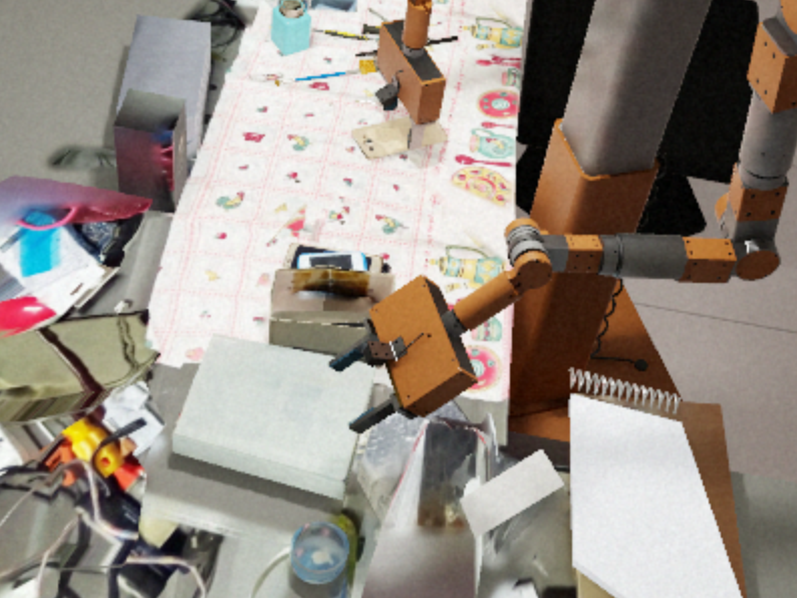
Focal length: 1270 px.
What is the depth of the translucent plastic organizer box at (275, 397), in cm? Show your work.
Physical size ~ 19.2 cm
Opposite edges: (255, 475), (288, 349)
Apparent size = sqrt((288 - 255)**2 + (475 - 349)**2) = 130 px
Depth = focal length * physical size / apparent size = 1270 * 19.2 / 130 = 187.6 cm
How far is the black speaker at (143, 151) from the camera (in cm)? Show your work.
Physical size ~ 10.8 cm
Opposite edges: (116, 152), (186, 150)
Apparent size = sqrt((186 - 116)**2 + (152 - 150)**2) = 70 px
Depth = focal length * physical size / apparent size = 1270 * 10.8 / 70 = 195.9 cm
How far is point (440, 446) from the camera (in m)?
1.765
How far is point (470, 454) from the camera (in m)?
1.757
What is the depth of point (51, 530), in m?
1.615
